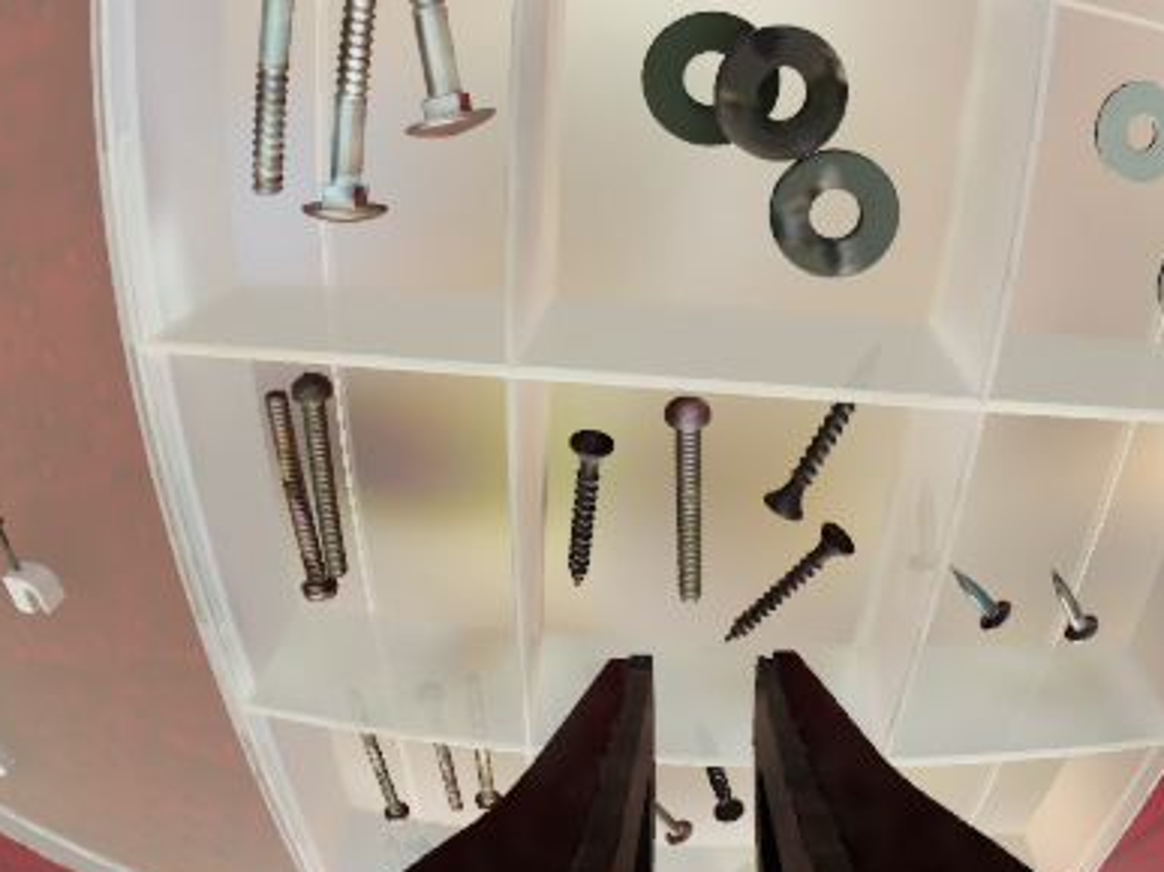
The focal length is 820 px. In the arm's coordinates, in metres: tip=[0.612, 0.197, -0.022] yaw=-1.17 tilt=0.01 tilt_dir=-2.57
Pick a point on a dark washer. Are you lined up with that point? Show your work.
Dark washer: pixel (669, 79)
Where the gripper would land: (701, 556)
Gap right in the picture ≈ -0.003 m
Gap up in the picture ≈ 0.069 m
Picture right, in the arm's axes = (cos(yaw), sin(yaw)) = (cos(-1.17), sin(-1.17)) = (0.390, -0.921)
Picture up, in the arm's axes = (-sin(yaw), cos(yaw)) = (0.921, 0.390)
Move = gap right × picture right + gap up × picture up = -0.003 × (0.390, -0.921) + 0.069 × (0.921, 0.390) = (0.062, 0.030) m
Goal = tip + move = (0.612, 0.197) + (0.062, 0.030) = (0.674, 0.227) m
Length of the move = √(0.062² + 0.030²) = 0.069 m
Lined up (within 0.02 m)? 0.069 ≥ 0.02, so no
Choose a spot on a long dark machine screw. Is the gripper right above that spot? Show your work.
Long dark machine screw: pixel (690, 416)
Where the gripper would land: (701, 556)
Gap right in the picture ≈ -0.002 m
Gap up in the picture ≈ 0.026 m
Picture right, in the arm's axes = (cos(yaw), sin(yaw)) = (cos(-1.17), sin(-1.17)) = (0.390, -0.921)
Picture up, in the arm's axes = (-sin(yaw), cos(yaw)) = (0.921, 0.390)
Move = gap right × picture right + gap up × picture up = -0.002 × (0.390, -0.921) + 0.026 × (0.921, 0.390) = (0.023, 0.012) m
Goal = tip + move = (0.612, 0.197) + (0.023, 0.012) = (0.635, 0.209) m
Length of the move = √(0.023² + 0.012²) = 0.026 m
Lined up (within 0.02 m)? 0.026 ≥ 0.02, so no
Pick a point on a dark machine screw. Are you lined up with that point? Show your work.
Dark machine screw: pixel (323, 485)
Where the gripper would land: (701, 556)
Gap right in the picture ≈ -0.057 m
Gap up in the picture ≈ 0.014 m
Picture right, in the arm's axes = (cos(yaw), sin(yaw)) = (cos(-1.17), sin(-1.17)) = (0.390, -0.921)
Picture up, in the arm's axes = (-sin(yaw), cos(yaw)) = (0.921, 0.390)
Move = gap right × picture right + gap up × picture up = -0.057 × (0.390, -0.921) + 0.014 × (0.921, 0.390) = (-0.009, 0.058) m
Goal = tip + move = (0.612, 0.197) + (-0.009, 0.058) = (0.603, 0.255) m
Length of the move = √((-0.009)² + 0.058²) = 0.059 m
Lined up (within 0.02 m)? 0.059 ≥ 0.02, so no
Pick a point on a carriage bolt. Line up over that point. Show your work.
Carriage bolt: pixel (437, 73)
Where the gripper would land: (701, 556)
Gap right in the picture ≈ -0.031 m
Gap up in the picture ≈ 0.071 m
Picture right, in the arm's axes = (cos(yaw), sin(yaw)) = (cos(-1.17), sin(-1.17)) = (0.390, -0.921)
Picture up, in the arm's axes = (-sin(yaw), cos(yaw)) = (0.921, 0.390)
Move = gap right × picture right + gap up × picture up = -0.031 × (0.390, -0.921) + 0.071 × (0.921, 0.390) = (0.053, 0.056) m
Goal = tip + move = (0.612, 0.197) + (0.053, 0.056) = (0.665, 0.253) m
Length of the move = √(0.053² + 0.056²) = 0.077 m
Already lined up (within 0.02 m)? 0.077 ≥ 0.02, so no
